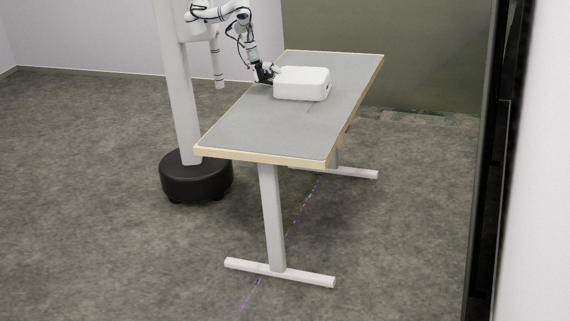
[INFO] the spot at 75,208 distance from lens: 374 cm
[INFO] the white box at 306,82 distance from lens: 298 cm
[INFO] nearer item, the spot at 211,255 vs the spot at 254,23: the spot at 211,255
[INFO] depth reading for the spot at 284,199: 365 cm
